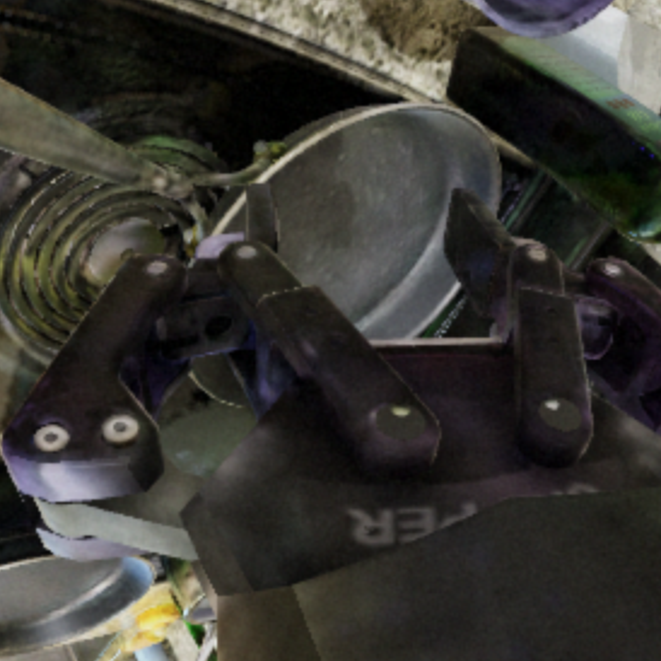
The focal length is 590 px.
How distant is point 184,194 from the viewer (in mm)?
270

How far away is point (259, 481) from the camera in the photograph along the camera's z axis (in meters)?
0.078

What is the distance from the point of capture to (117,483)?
7.8cm

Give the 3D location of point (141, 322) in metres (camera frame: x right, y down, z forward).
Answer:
(-0.034, -0.001, 0.102)

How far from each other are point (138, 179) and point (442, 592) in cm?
22.7

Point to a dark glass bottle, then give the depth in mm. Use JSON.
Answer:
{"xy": [594, 143], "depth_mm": 382}

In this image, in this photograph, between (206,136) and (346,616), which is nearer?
(346,616)

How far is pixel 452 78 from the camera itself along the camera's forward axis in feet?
1.556

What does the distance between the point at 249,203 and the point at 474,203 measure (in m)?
0.061

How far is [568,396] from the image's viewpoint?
86 mm

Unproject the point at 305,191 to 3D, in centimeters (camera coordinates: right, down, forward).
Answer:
(-1.6, -9.2, 38.6)

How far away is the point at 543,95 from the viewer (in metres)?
0.403

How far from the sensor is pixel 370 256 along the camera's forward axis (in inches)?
18.94

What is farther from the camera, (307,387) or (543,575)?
(307,387)

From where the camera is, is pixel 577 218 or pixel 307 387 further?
pixel 577 218

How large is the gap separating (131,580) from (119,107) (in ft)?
1.938

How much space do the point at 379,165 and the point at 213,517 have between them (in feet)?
1.205

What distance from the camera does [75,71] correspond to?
9.99 inches
